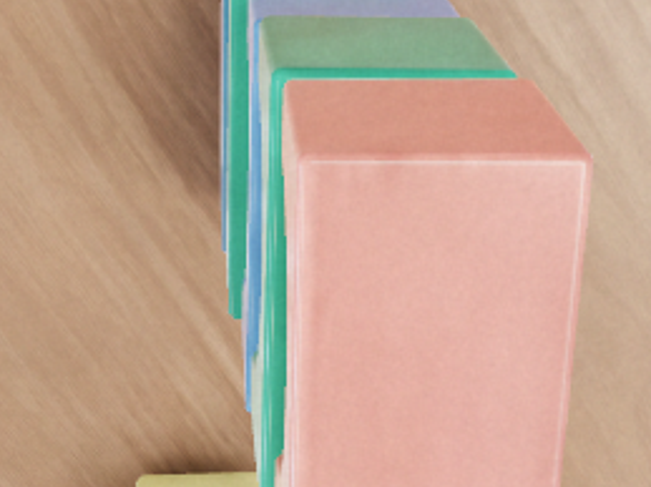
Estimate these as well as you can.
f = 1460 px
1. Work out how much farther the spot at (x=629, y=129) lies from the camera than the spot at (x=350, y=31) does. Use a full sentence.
The spot at (x=629, y=129) is more remote from the camera than the spot at (x=350, y=31) by 0.112 m.
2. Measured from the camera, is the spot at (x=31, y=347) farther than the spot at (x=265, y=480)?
yes
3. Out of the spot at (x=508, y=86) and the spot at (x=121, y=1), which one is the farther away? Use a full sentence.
Of the spot at (x=508, y=86) and the spot at (x=121, y=1), the one with the larger depth is the spot at (x=121, y=1).
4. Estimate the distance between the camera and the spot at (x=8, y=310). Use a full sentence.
The z-distance from the camera to the spot at (x=8, y=310) is 0.304 m.
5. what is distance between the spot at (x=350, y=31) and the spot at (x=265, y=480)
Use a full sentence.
The 3D distance between the spot at (x=350, y=31) and the spot at (x=265, y=480) comes to 0.059 m.
